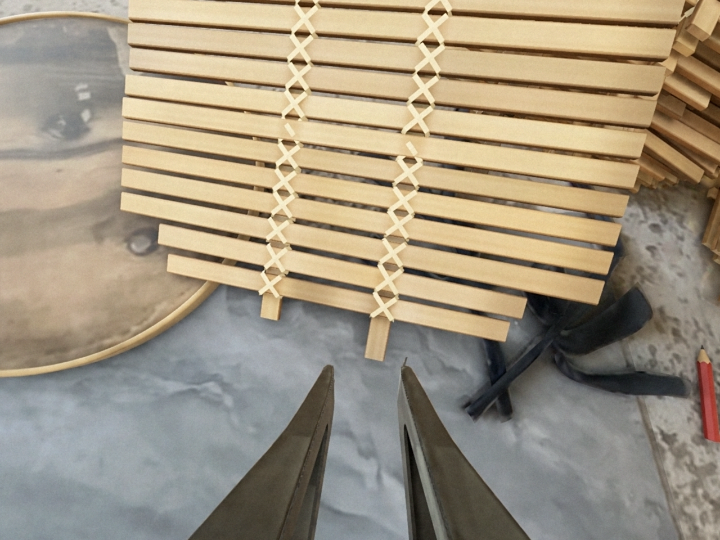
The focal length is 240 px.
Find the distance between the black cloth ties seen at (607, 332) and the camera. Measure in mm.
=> Roughly 206 millimeters.
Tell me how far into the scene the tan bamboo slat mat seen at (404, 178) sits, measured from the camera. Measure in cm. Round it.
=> Roughly 15 centimeters.
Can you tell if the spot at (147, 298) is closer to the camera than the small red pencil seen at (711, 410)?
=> Yes.
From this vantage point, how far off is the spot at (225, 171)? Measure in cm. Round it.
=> Roughly 16 centimeters.
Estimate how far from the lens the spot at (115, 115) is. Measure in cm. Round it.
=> Roughly 20 centimeters.
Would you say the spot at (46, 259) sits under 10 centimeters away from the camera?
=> No.
